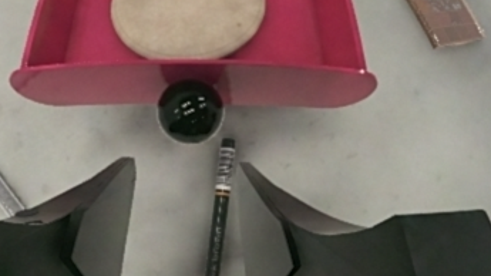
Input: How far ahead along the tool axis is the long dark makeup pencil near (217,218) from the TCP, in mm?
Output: 8 mm.
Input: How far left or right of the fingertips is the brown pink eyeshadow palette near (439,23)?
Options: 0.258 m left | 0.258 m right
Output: 0.258 m right
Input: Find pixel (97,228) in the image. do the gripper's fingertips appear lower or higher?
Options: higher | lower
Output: higher
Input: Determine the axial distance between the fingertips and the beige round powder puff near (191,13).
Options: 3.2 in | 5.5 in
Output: 3.2 in
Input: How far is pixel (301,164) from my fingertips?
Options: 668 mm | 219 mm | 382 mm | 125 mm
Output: 125 mm
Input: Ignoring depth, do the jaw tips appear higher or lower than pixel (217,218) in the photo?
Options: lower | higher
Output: higher
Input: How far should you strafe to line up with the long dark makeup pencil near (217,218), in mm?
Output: 16 mm right.
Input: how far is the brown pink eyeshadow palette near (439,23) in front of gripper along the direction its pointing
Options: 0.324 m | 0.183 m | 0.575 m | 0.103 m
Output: 0.183 m
